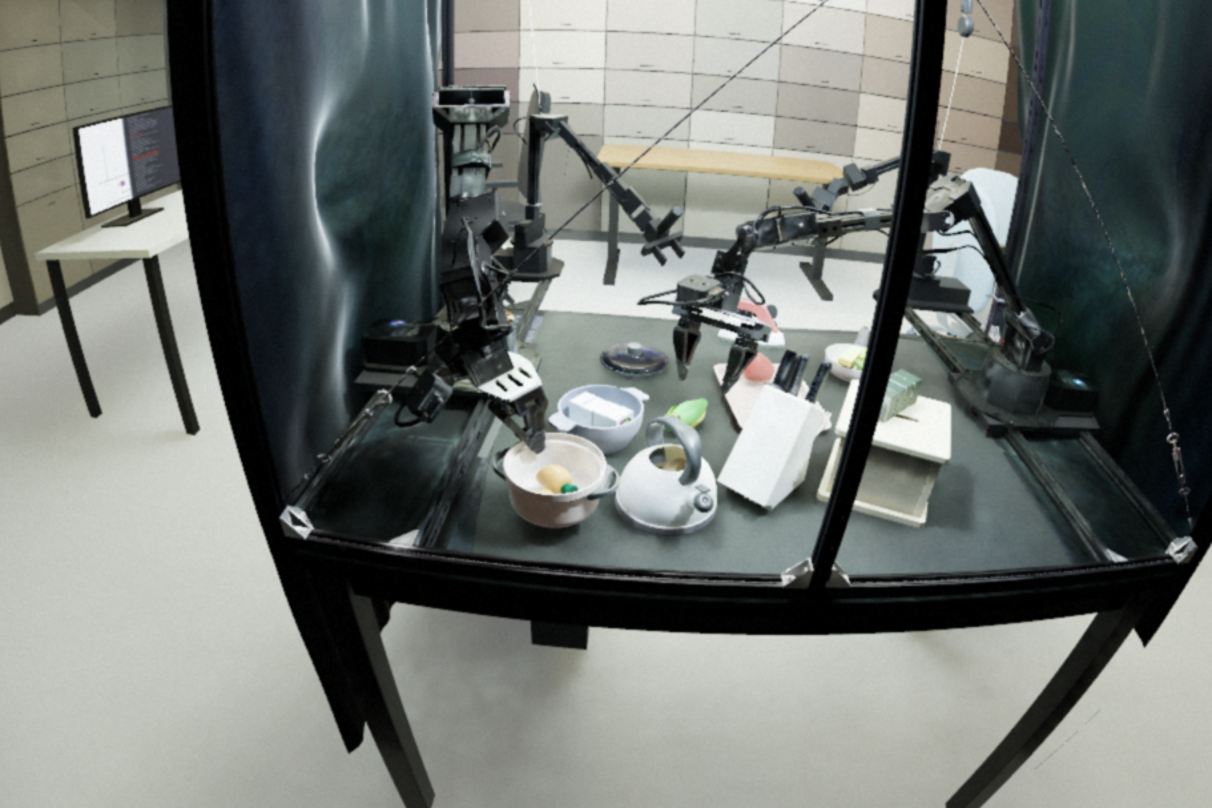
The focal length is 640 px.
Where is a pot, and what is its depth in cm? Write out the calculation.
Pixel: (523, 471)
Endpoints: (511, 501), (602, 453)
Size in the image = sqrt((602 - 511)^2 + (501 - 453)^2) = 103 px
Physical size: about 12.0 cm
Depth = focal length * physical size / size in the image = 640 * 12.0 / 103 = 74.6 cm
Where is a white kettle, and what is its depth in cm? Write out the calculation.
Pixel: (653, 489)
Endpoints: (630, 459), (716, 504)
Size in the image = sqrt((716 - 630)^2 + (504 - 459)^2) = 97 px
Physical size: about 11.7 cm
Depth = focal length * physical size / size in the image = 640 * 11.7 / 97 = 77.2 cm
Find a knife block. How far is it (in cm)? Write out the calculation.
Pixel: (784, 433)
Endpoints: (750, 500), (800, 399)
Size in the image = sqrt((800 - 750)^2 + (500 - 399)^2) = 113 px
Physical size: about 13.7 cm
Depth = focal length * physical size / size in the image = 640 * 13.7 / 113 = 77.6 cm
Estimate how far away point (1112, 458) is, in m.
0.810
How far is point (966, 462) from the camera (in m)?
0.848
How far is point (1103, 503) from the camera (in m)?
0.734
